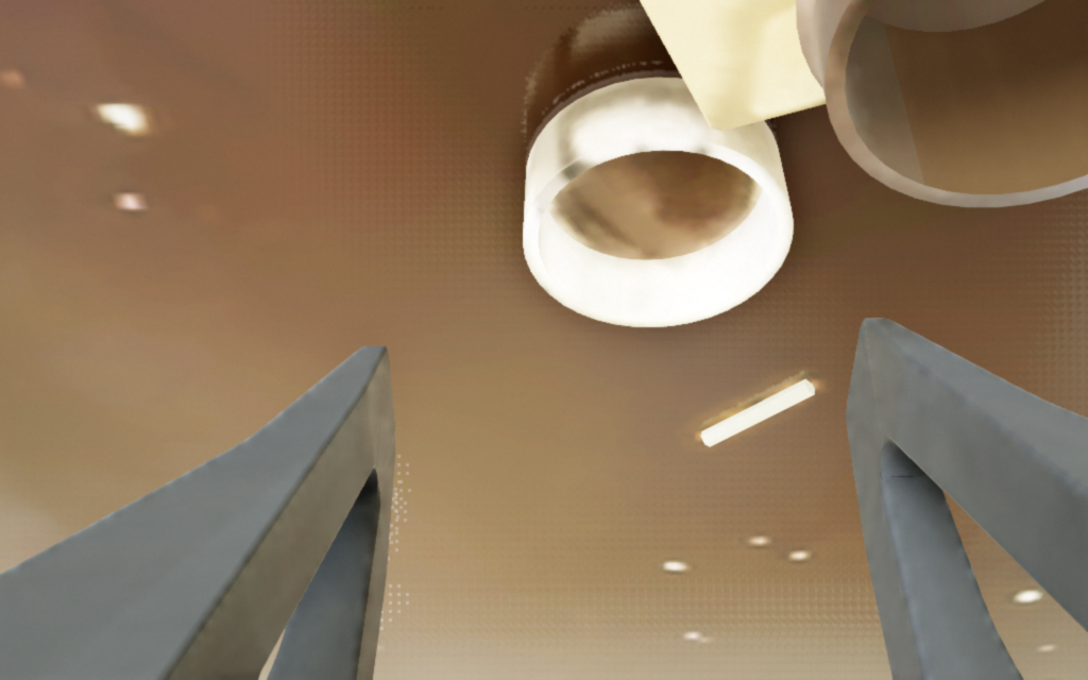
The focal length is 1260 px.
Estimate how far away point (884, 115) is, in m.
0.109
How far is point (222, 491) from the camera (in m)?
0.094
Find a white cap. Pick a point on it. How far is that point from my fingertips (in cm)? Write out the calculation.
Where the fingertips would meet: at (621, 379), depth ~ 14.2 cm
White cap: at (689, 207), depth ~ 17.6 cm
Forward = object depth - fingertip depth = 17.6 - 14.2 = 3.4 cm
Right of the fingertips ~ 1.1 cm
Down from the fingertips ~ -2.3 cm
Distance = sqrt(forward**2 + right**2 + down**2) = sqrt(3.4**2 + 1.1**2 + (-2.3)**2) = 4.2 cm
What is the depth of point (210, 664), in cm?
7.5
